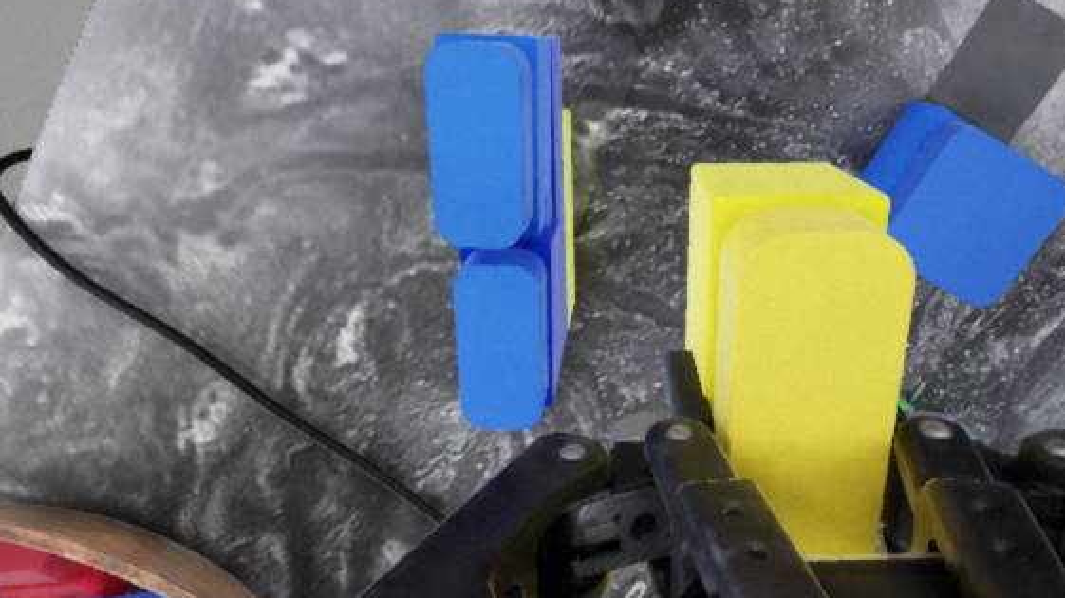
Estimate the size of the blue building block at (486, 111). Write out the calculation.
Physical size ≈ 6.5 cm
Opposite edges: (486, 34), (486, 248)
Size in the image = 248 − 34 = 214 px
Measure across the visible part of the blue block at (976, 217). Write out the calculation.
Physical size ≈ 8.0 cm
Opposite edges: (877, 153), (1032, 254)
Size in the image = √((1032 − 877)² + (254 − 153)²) = 185 px
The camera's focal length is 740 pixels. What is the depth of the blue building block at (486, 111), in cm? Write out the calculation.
Depth = focal length × physical size / size in the image = 740 × 6.5 / 214 = 22.5 cm
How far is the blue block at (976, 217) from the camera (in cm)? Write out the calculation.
Depth = focal length × physical size / size in the image = 740 × 8.0 / 185 = 32.0 cm
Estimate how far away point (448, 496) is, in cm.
42.8
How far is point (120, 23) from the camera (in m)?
0.335
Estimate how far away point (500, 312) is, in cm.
24.1
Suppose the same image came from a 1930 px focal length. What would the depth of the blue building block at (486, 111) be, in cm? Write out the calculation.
Depth = focal length × physical size / size in the image = 1930 × 6.5 / 214 = 58.6 cm
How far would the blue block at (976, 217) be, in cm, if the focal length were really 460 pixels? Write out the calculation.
Depth = focal length × physical size / size in the image = 460 × 8.0 / 185 = 19.9 cm
